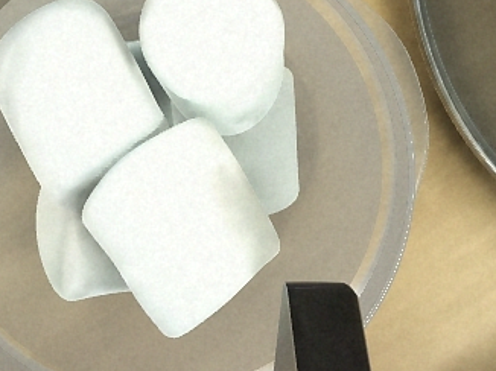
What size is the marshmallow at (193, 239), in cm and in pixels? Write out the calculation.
Actual span ≈ 3.2 cm
Edges: (132, 150), (233, 296)
Span in pixels = √((233 − 132)² + (296 − 150)²) = 178 px
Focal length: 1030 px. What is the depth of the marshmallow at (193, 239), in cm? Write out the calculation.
Distance = focal length × actual span / span in pixels = 1030 × 3.2 / 178 = 18.5 cm
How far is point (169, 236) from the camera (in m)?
0.183
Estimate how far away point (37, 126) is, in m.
0.188
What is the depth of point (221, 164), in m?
0.188
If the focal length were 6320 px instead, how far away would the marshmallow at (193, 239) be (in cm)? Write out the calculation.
Distance = focal length × actual span / span in pixels = 6320 × 3.2 / 178 = 113.6 cm
